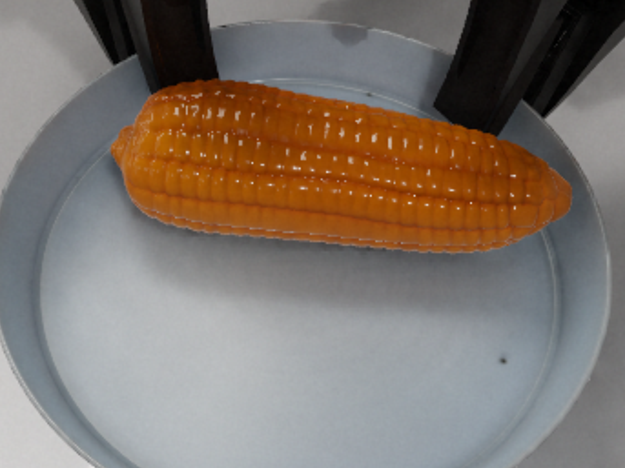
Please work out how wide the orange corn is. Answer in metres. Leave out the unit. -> 0.042
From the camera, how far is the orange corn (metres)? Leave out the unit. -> 0.308
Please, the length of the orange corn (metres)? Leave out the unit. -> 0.135
